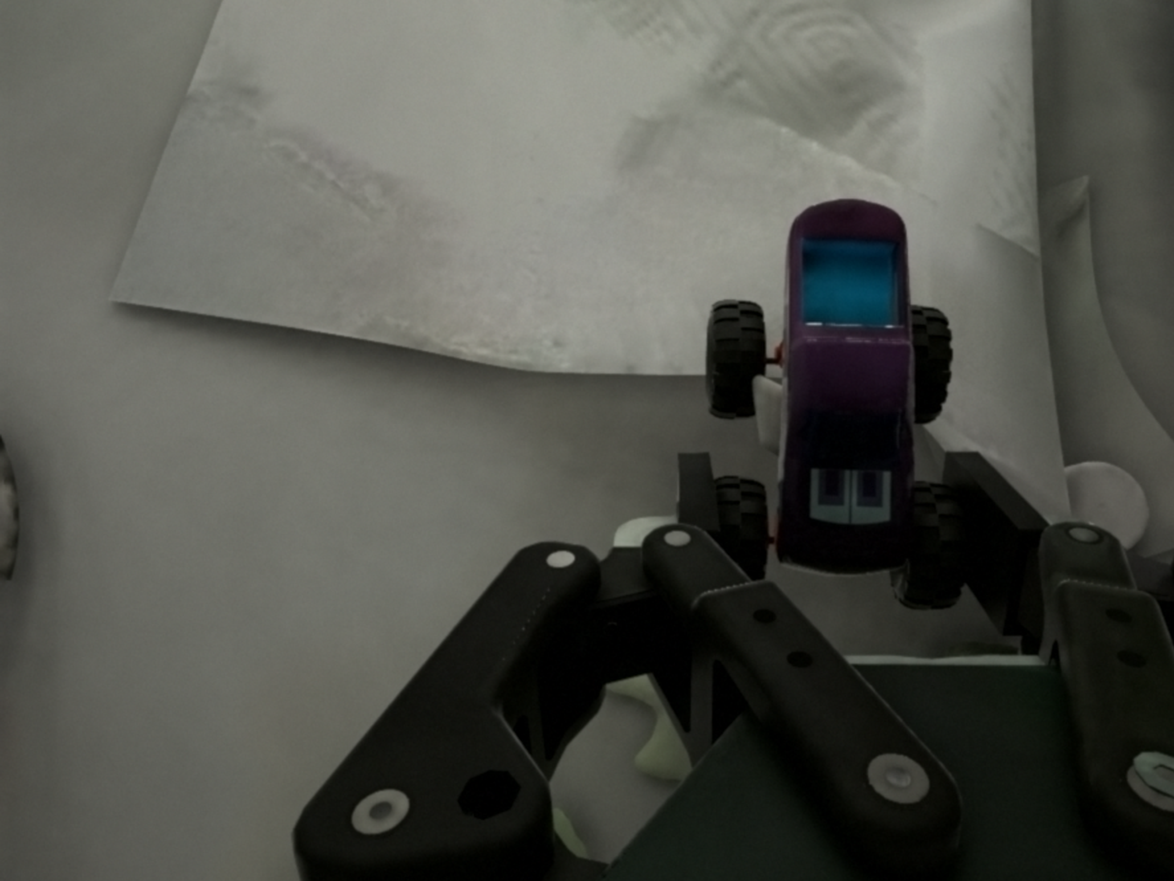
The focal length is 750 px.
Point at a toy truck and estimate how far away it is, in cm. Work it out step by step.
Position in the image: (845, 382)
Edge pixels: (816, 204), (844, 576)
Apparent size = sqrt((844 - 816)^2 + (576 - 204)^2) = 373 px
Actual size ≈ 7.1 cm
Depth = focal length * actual size / apparent size = 750 * 7.1 / 373 = 14.3 cm
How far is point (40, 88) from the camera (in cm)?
26.9
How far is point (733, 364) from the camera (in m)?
0.159
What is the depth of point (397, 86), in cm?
25.2
